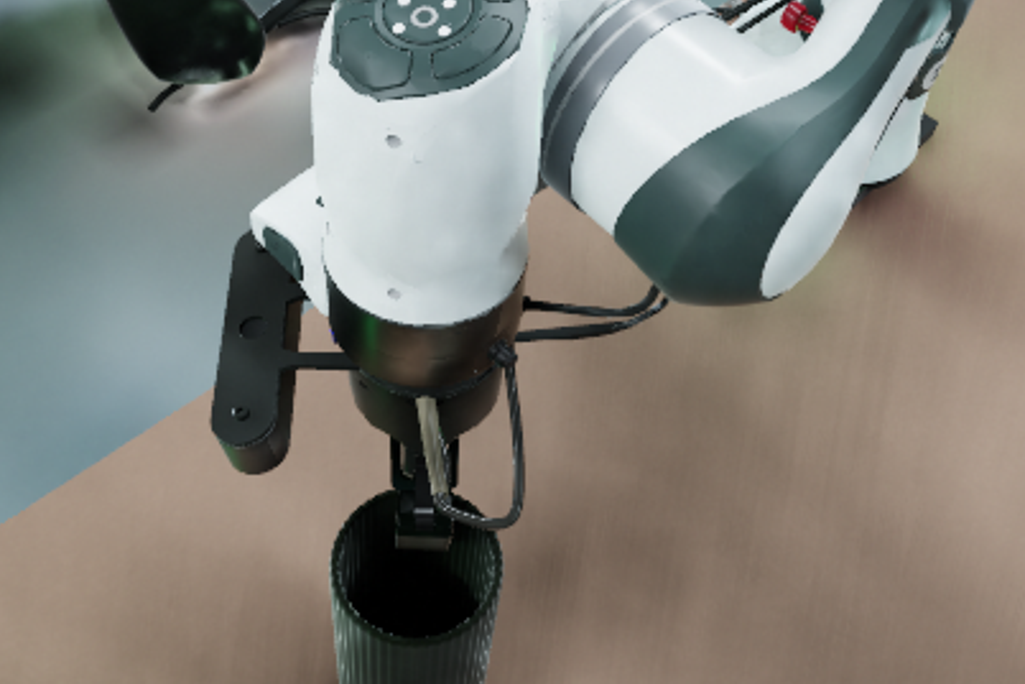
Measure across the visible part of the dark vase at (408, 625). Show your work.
Physical span ~ 9.2 cm
Opposite edges: (332, 612), (491, 640)
Span in pixels = sqrt((491 - 332)**2 + (640 - 612)**2) = 161 px
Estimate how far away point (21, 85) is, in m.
2.135
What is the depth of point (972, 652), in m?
0.897
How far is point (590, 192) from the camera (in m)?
0.499
